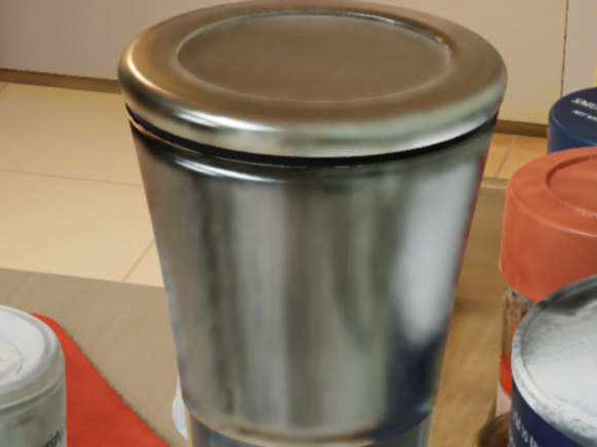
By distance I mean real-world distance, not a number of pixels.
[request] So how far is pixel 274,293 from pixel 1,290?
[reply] Roughly 41.1 cm.
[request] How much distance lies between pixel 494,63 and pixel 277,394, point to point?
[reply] Close to 6.6 cm.
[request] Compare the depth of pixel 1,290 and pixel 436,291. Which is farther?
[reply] Pixel 1,290 is farther.
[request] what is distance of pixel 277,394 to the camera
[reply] Roughly 43.3 cm.
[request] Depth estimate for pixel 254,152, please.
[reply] Roughly 40.9 cm from the viewpoint.
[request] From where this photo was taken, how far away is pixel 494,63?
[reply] 43.3 cm from the camera.
